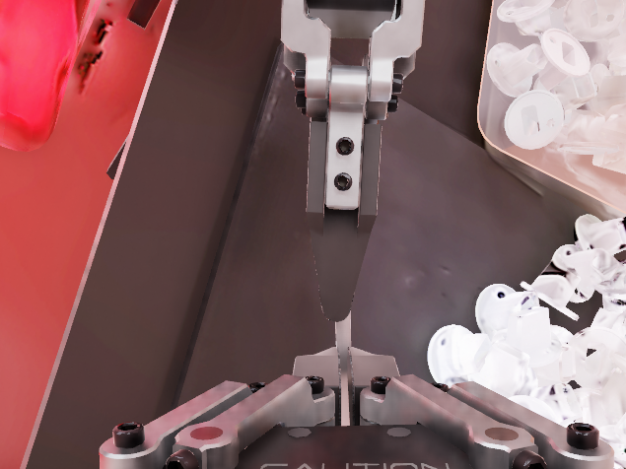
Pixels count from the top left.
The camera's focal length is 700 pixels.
Distance from camera: which is greater, the surface at (475, 415) or the surface at (383, 68)?
the surface at (383, 68)
How far is the white flanged plug @ (552, 284) from me, looking through this camera?
357 mm
Estimate how far the surface at (402, 117) lies from the white flanged plug @ (552, 284) in the physical scene.
116 mm
